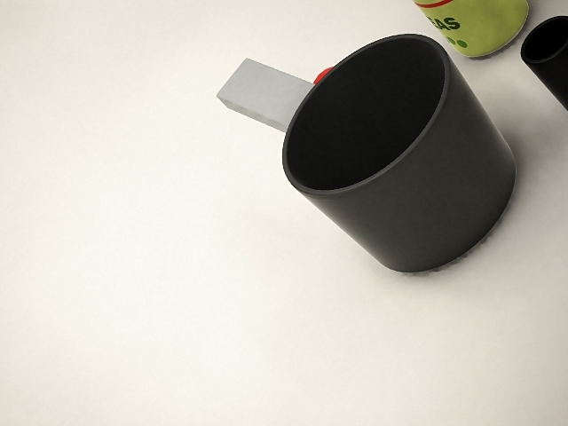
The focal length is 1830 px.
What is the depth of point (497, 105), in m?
0.90
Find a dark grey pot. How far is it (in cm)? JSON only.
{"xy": [406, 142], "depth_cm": 90.2}
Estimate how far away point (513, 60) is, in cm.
91.3
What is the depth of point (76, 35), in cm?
124.3
